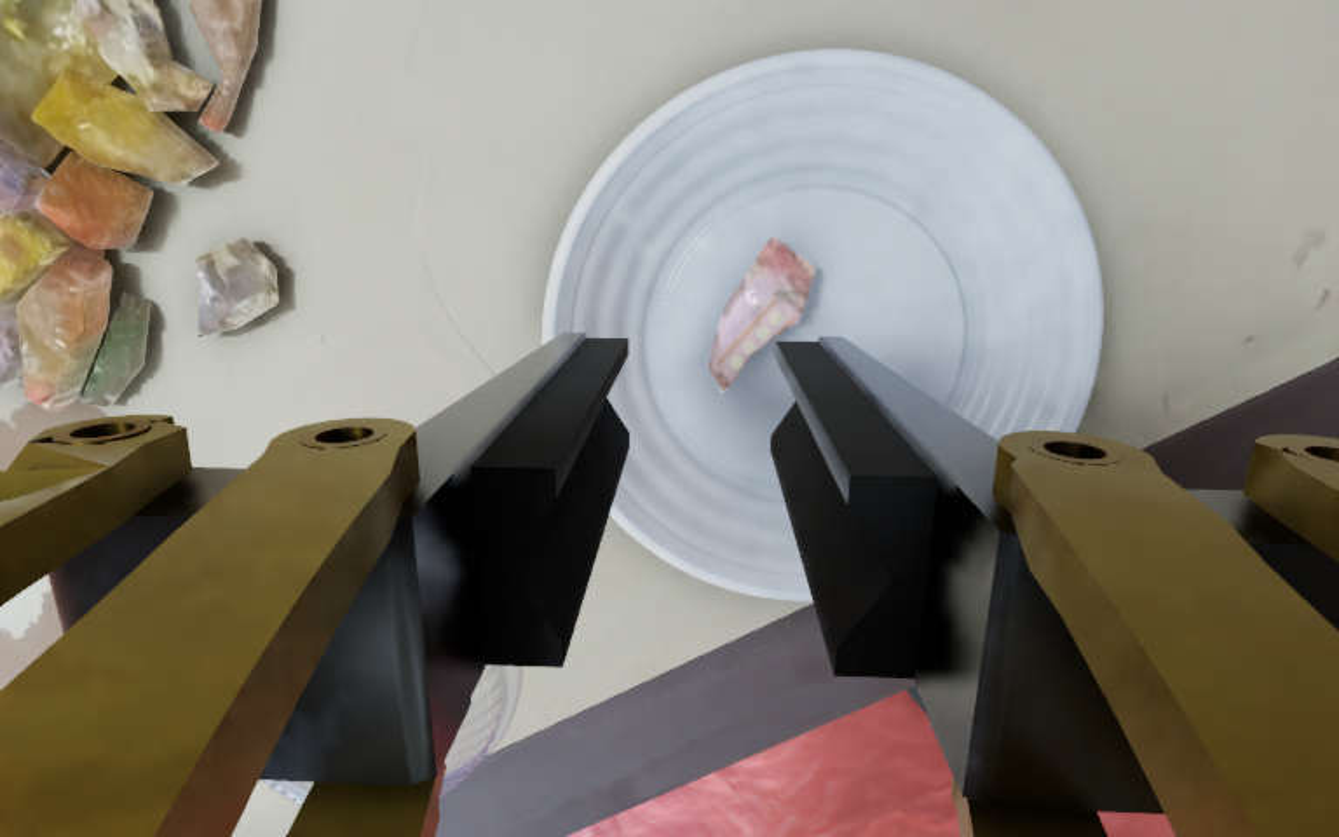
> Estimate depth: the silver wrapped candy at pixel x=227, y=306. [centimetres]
17.7cm.
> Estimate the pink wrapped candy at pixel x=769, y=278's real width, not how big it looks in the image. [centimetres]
1.4cm.
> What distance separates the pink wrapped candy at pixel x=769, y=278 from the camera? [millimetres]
168mm.
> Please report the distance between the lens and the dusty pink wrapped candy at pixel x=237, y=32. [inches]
6.3in.
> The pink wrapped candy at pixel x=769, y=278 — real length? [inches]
1.4in.
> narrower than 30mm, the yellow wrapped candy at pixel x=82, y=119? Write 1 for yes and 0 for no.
1
